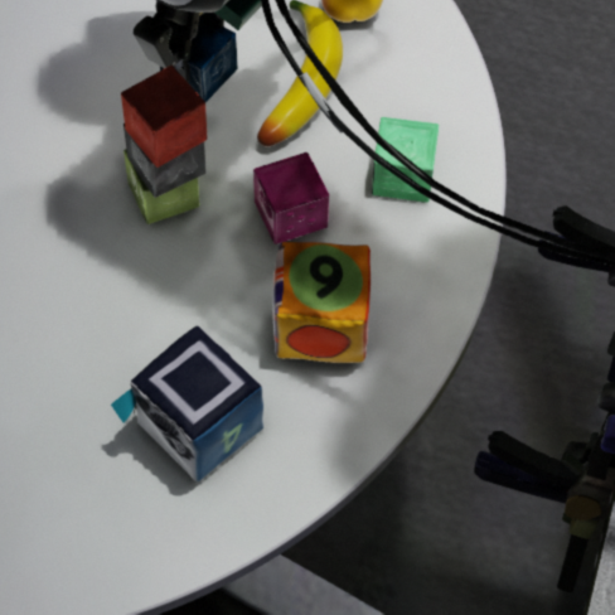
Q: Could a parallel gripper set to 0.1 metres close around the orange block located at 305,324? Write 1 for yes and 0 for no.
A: 1
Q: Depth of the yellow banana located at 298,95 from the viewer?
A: Around 1.5 metres.
